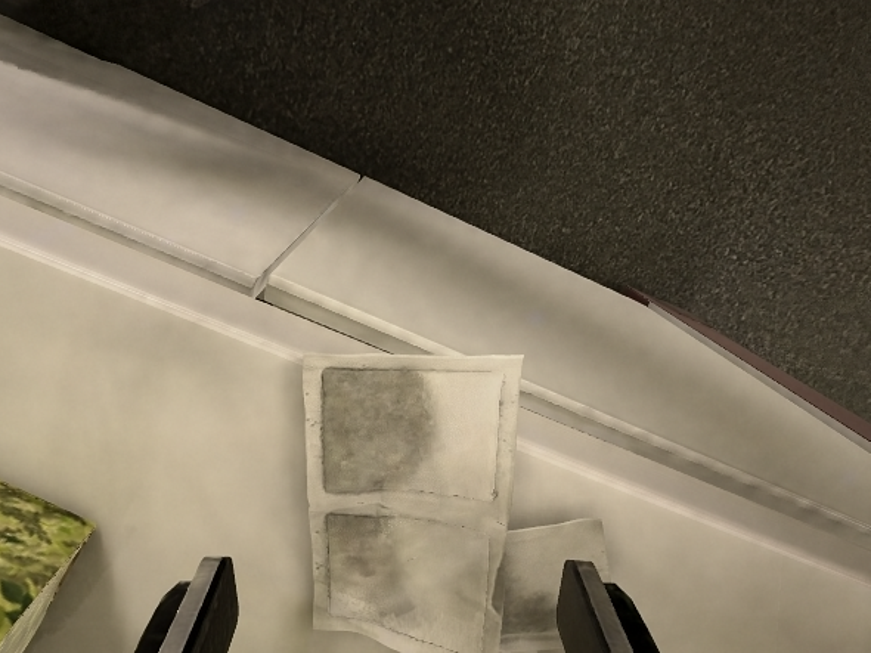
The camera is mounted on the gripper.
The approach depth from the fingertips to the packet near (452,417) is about 2 inches.
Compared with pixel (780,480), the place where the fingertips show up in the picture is lower.
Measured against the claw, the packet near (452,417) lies right.
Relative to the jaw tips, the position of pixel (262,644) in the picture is lower.
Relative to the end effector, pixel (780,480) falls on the right.
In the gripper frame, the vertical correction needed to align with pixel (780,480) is 3 inches down.
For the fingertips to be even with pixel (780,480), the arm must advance 5 inches.
